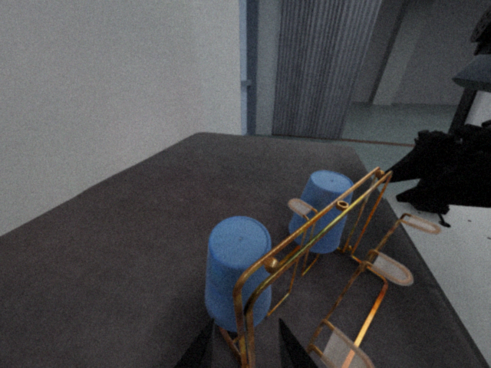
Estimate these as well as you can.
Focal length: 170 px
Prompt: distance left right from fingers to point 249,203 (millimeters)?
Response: 10 right

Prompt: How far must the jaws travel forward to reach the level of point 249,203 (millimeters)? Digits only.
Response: 316

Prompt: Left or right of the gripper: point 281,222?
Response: right

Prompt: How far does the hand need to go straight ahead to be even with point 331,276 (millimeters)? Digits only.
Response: 161

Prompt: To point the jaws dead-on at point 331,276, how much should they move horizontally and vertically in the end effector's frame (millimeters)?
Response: 135 right; 60 down

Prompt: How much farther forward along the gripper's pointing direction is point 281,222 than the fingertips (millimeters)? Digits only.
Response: 260

